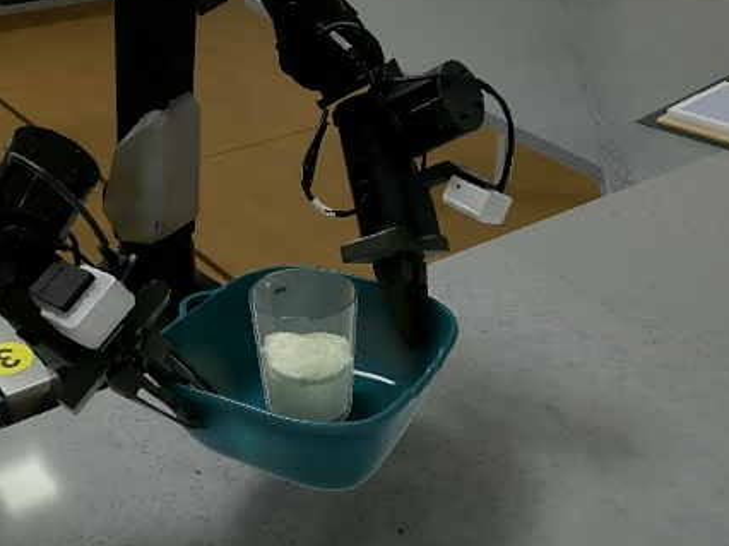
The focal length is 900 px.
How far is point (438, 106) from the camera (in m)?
0.676
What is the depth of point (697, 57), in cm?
178.3
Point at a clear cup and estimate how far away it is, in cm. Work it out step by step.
Pixel: (298, 380)
Edge pixels: (257, 344), (353, 344)
Span in pixels = 353 - 257 = 96 px
Real span ≈ 7.3 cm
Distance from the camera = focal length · real span / span in pixels = 900 · 7.3 / 96 = 68.4 cm
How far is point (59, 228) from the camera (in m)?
0.585
